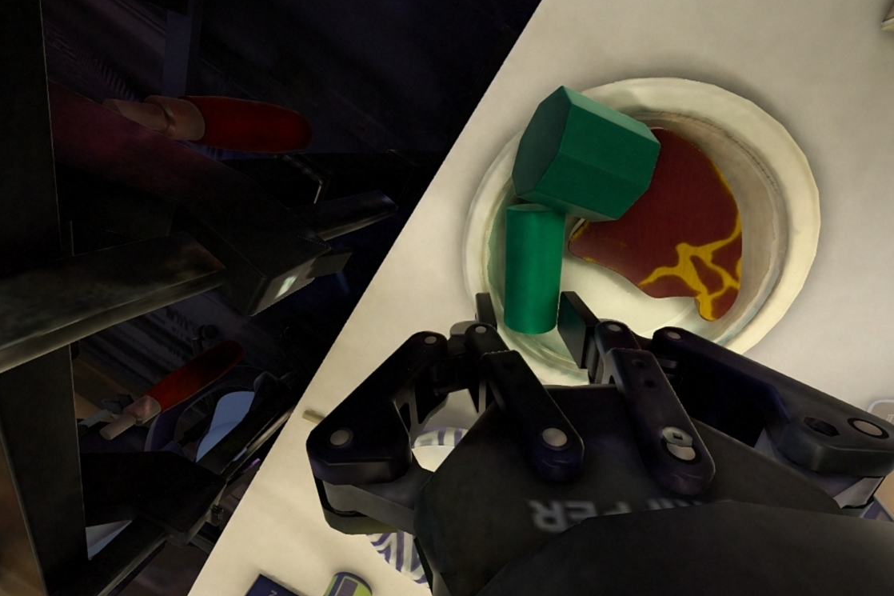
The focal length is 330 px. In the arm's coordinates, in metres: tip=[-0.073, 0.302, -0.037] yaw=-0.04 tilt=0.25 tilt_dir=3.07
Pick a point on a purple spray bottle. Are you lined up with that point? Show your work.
Purple spray bottle: pixel (352, 595)
Where the gripper would land: (526, 291)
Gap right in the image ≈ -0.161 m
Gap up in the image ≈ -0.358 m
Image right, in the arm's axes = (cos(yaw), sin(yaw)) = (cos(-0.04), sin(-0.04)) = (0.999, -0.040)
Image up, in the arm's axes = (-sin(yaw), cos(yaw)) = (0.040, 0.999)
Move = gap right × image right + gap up × image up = -0.161 × (0.999, -0.040) + (-0.358) × (0.040, 0.999) = (-0.175, -0.351) m
Goal = tip + move = (-0.073, 0.302) + (-0.175, -0.351) = (-0.248, -0.049) m
Length of the move = √((-0.175)² + (-0.351)²) = 0.392 m
Lined up (within 0.02 m)? 0.392 ≥ 0.02, so no
